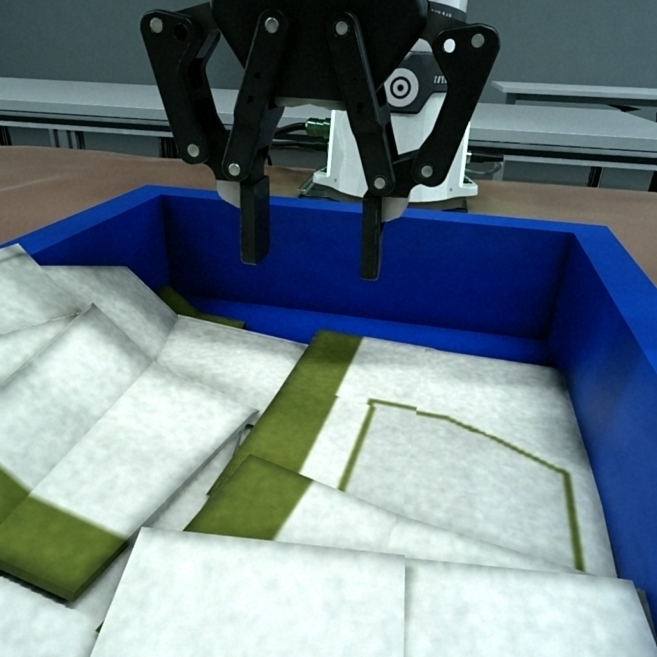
From where the picture was taken, the point at x=302, y=354 is about 29.6 cm away.
The depth of the point at x=524, y=361 is 31.8 cm.
Of the point at x=578, y=219 and the point at x=108, y=361, the one sitting further away is the point at x=578, y=219.
